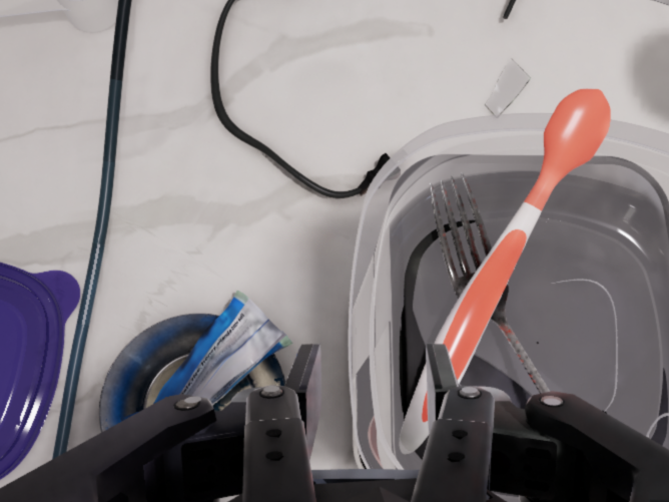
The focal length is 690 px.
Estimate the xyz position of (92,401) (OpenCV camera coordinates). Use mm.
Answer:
(-181, 113, 533)

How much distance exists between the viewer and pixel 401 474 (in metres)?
0.132

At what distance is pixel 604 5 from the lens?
2.163ft

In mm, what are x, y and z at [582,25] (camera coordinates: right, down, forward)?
(237, -215, 651)

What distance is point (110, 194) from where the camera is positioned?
1.689ft

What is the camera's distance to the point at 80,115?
60.1 cm

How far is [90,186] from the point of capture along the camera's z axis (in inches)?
22.97

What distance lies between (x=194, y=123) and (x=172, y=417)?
1.579ft

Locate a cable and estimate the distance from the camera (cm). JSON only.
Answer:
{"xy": [84, 306], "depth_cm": 50.5}

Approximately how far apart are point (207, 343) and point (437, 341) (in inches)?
10.93

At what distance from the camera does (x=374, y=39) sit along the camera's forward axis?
2.087ft

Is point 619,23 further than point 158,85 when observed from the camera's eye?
Yes

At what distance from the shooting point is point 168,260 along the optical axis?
56.8 cm

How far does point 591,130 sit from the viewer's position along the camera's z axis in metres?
0.269

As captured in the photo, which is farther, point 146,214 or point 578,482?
point 146,214

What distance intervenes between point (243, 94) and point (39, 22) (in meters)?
0.186

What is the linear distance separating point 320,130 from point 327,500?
1.662ft

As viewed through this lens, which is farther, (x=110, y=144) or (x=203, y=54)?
(x=203, y=54)
